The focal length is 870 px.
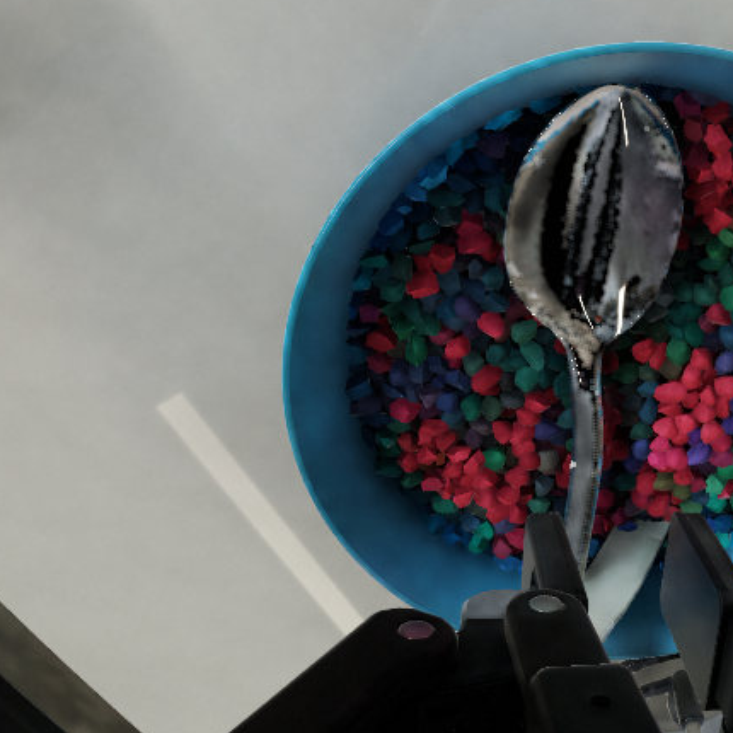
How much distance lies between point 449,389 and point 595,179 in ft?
0.23

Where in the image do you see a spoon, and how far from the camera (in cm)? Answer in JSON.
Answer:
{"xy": [624, 213], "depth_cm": 20.5}

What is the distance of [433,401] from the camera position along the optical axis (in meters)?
0.23

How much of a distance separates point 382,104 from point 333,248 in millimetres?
66

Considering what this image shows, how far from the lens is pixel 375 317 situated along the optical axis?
220 mm

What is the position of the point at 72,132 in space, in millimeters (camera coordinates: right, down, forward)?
(-88, -73, 249)

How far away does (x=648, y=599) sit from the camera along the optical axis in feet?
0.82

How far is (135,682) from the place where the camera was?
1.201 ft

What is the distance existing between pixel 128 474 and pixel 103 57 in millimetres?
148

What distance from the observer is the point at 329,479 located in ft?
0.74

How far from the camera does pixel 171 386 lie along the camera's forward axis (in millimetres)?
290

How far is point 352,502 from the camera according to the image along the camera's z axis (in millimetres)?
233

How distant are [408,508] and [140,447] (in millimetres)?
108

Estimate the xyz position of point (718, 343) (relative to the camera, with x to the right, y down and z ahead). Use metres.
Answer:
(0.093, -0.009, 0.221)

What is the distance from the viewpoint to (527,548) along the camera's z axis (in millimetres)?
154
